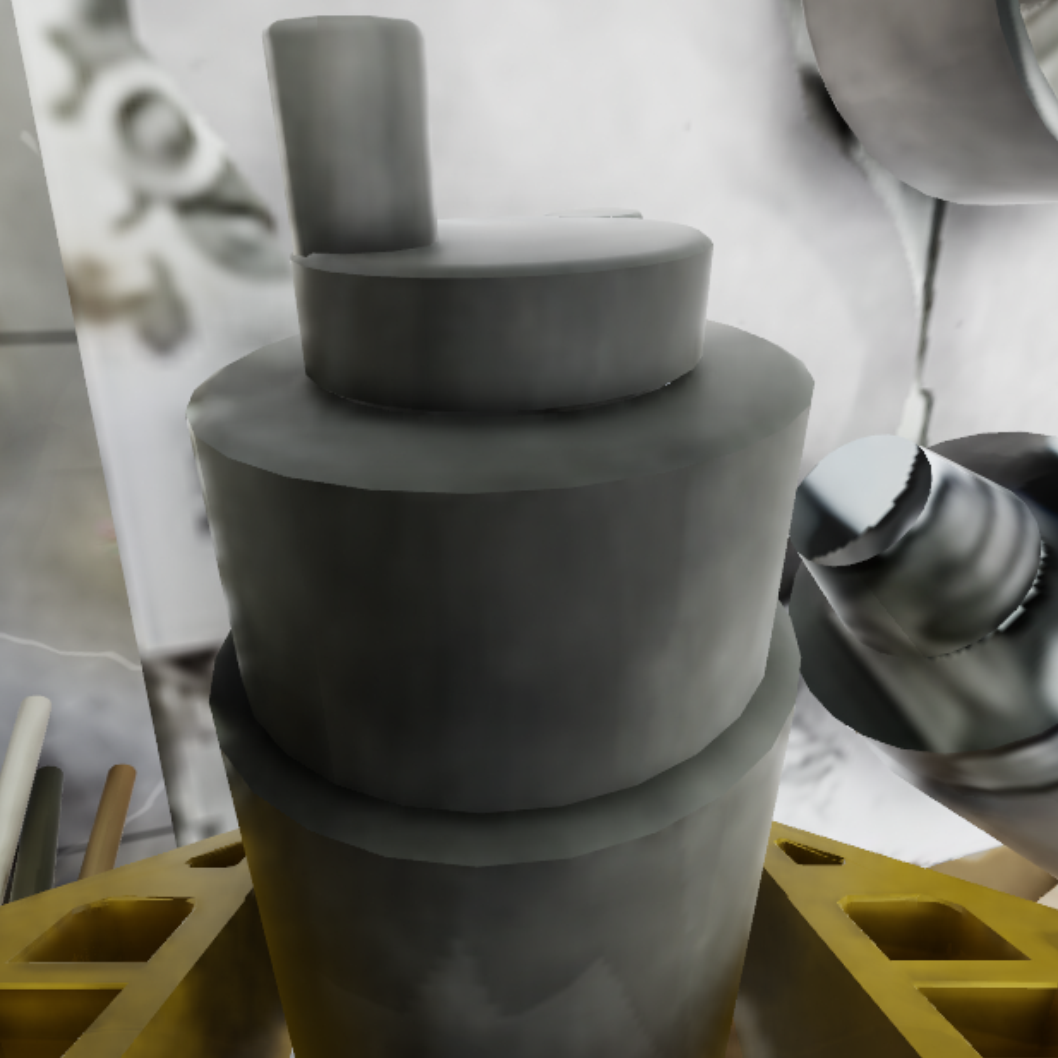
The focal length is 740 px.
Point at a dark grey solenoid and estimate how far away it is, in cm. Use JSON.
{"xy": [504, 883], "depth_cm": 4.4}
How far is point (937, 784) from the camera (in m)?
0.10
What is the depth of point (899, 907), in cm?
6.9
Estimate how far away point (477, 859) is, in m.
0.04
